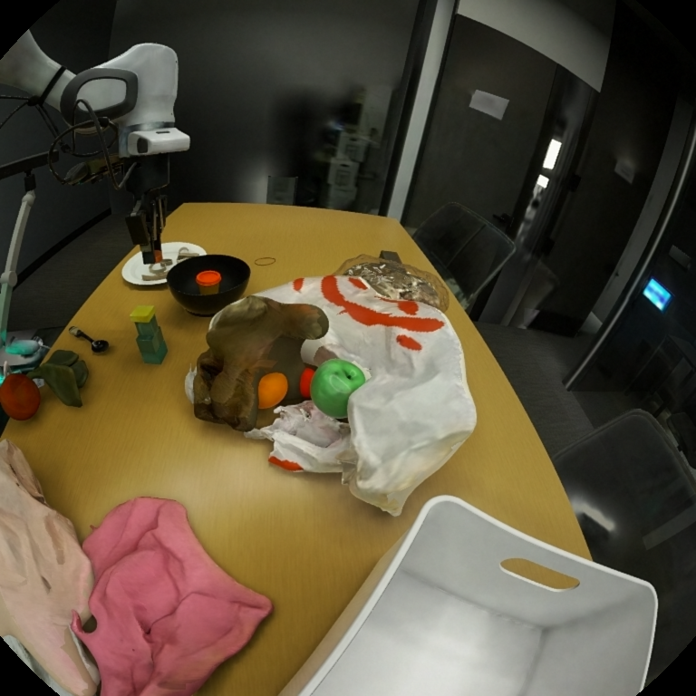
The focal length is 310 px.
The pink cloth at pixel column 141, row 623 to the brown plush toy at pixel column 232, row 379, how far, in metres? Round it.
roughly 0.30 m
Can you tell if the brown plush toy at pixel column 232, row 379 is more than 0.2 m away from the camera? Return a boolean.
true
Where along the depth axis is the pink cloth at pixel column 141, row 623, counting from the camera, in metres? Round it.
roughly 0.17 m
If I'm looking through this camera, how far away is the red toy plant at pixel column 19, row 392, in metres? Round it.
roughly 0.27 m
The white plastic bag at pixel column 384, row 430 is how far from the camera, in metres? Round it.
roughly 0.32 m
